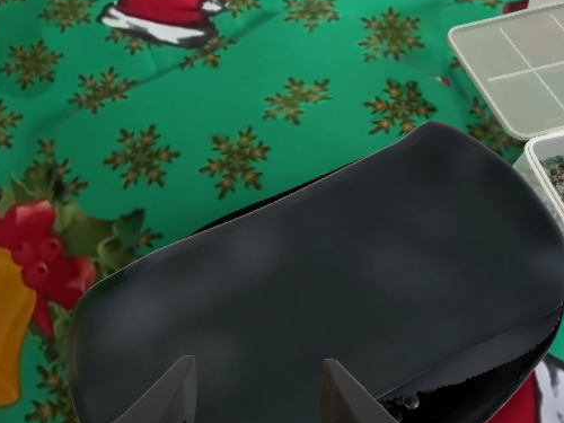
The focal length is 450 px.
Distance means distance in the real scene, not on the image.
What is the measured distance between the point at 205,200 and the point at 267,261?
85mm

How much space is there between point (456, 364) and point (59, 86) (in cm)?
28.8

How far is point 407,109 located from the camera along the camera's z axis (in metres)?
0.280

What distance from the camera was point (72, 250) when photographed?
24.5cm

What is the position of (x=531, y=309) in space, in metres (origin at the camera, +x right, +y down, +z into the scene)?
(0.095, 0.038, 0.176)

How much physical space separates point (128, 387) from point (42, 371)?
0.082m

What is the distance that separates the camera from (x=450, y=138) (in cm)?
20.7

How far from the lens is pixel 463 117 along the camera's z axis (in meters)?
0.277

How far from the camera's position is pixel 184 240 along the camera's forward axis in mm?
193

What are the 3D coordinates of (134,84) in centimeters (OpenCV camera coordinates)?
(-9.9, -8.6, 29.5)

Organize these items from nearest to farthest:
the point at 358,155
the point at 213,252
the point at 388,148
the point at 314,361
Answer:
the point at 314,361
the point at 213,252
the point at 388,148
the point at 358,155

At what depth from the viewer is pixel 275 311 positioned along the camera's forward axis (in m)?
0.177

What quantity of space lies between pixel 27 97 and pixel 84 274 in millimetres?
139

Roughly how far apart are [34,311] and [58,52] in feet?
0.612

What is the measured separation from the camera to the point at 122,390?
16.5 cm

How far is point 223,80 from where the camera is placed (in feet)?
0.964

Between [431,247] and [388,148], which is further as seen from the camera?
[388,148]

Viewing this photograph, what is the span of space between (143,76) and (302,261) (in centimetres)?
18.9

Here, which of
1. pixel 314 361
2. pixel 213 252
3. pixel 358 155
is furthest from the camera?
pixel 358 155

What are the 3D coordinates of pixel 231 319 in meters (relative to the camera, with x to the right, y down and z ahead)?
(-0.020, 0.043, 0.176)

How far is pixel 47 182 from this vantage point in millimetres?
264

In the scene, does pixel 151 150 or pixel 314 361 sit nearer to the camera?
pixel 314 361

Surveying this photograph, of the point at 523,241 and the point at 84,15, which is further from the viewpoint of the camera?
the point at 84,15
